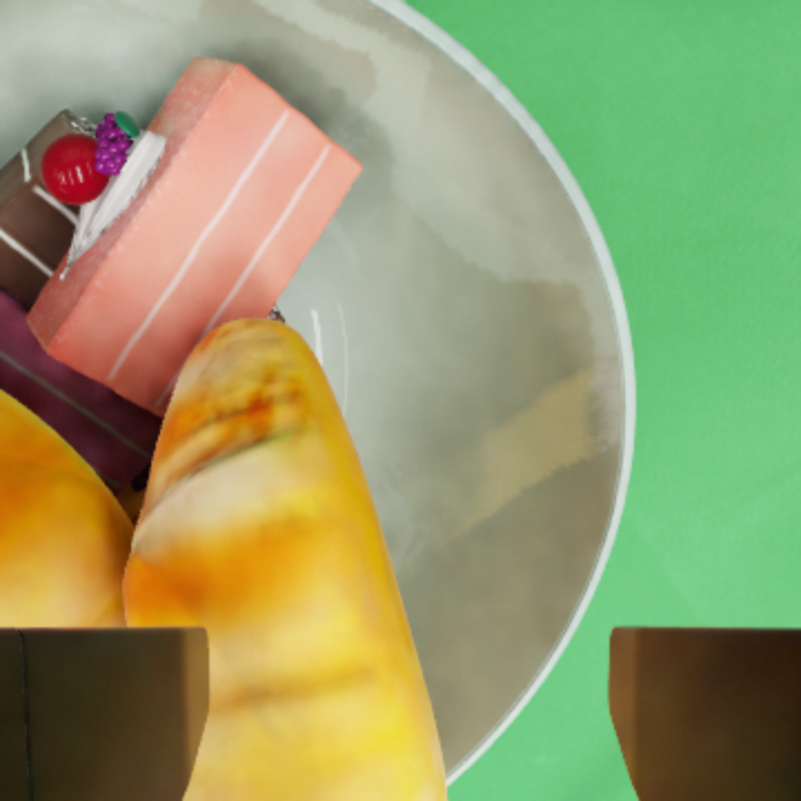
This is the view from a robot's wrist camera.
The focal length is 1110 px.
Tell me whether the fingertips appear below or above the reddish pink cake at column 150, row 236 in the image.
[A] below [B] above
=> A
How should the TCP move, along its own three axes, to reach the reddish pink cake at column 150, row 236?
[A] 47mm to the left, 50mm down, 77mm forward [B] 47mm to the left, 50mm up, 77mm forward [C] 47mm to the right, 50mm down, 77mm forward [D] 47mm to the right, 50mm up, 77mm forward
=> B
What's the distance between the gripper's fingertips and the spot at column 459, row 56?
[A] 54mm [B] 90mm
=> B
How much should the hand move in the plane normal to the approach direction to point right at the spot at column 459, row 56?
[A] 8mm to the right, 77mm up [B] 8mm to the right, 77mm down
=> A
